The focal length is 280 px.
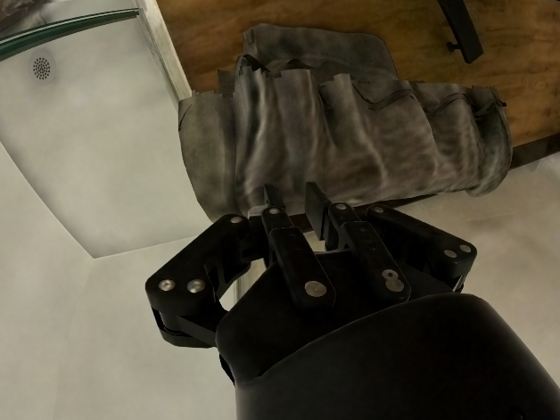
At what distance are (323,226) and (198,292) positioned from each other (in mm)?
84

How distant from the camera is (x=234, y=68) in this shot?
0.622 m

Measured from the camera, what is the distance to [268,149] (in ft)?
0.551

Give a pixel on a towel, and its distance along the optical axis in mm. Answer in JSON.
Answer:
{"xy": [355, 107], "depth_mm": 179}

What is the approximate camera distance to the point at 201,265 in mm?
93

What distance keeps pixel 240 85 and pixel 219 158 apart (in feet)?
0.163

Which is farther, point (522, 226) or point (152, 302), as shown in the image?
point (522, 226)

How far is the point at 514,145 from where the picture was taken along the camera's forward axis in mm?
903

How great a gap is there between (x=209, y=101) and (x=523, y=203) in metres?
1.073

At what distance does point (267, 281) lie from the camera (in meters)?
0.090

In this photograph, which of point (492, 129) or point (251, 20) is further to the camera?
point (251, 20)

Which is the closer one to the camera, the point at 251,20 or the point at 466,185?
the point at 466,185

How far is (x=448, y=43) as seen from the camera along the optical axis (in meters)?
0.602

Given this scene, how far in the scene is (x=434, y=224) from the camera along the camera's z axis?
783 mm

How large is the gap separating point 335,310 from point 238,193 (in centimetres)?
11.1

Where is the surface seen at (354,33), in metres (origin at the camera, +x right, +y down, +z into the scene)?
(0.196, -0.443, 0.582)

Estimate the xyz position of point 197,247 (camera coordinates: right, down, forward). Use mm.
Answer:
(-31, 15, 101)

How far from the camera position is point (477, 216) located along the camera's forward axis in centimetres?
75.2
